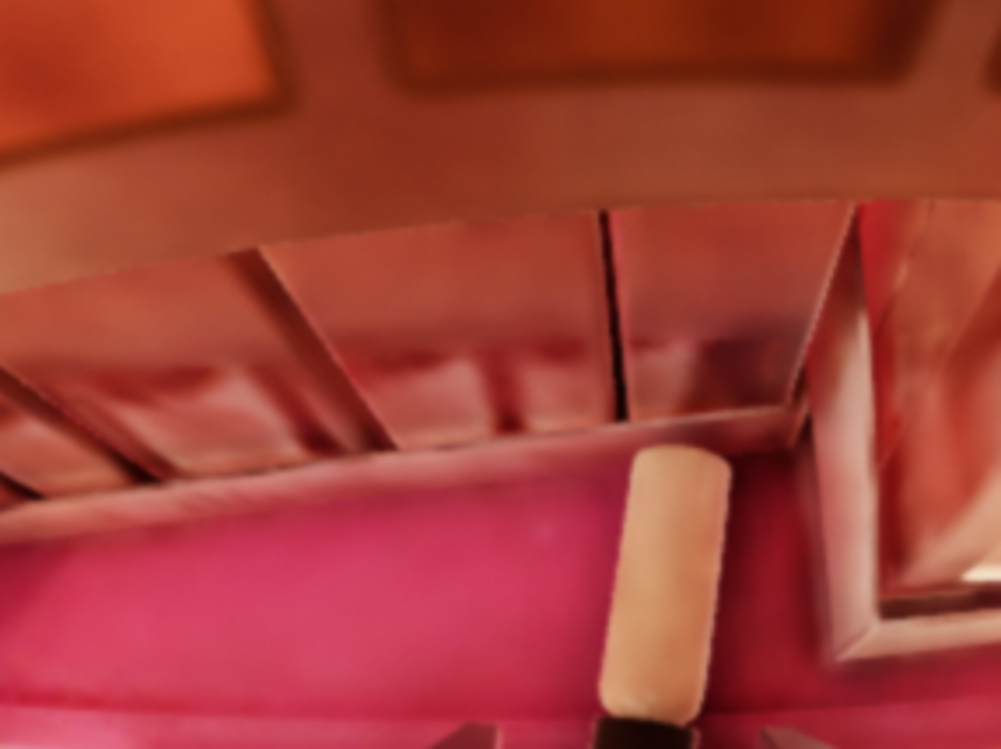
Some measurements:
1. Longest side of the black-capped tester at pixel (649, 673) — how long?
Taking its longest dimension, the black-capped tester at pixel (649, 673) measures about 3.8 cm.
2. Estimate depth: the black-capped tester at pixel (649, 673).
In camera coordinates, the black-capped tester at pixel (649, 673) has a depth of 12.1 cm.
3. Quick one: is the black-capped tester at pixel (649, 673) under 3 cm wide?
yes
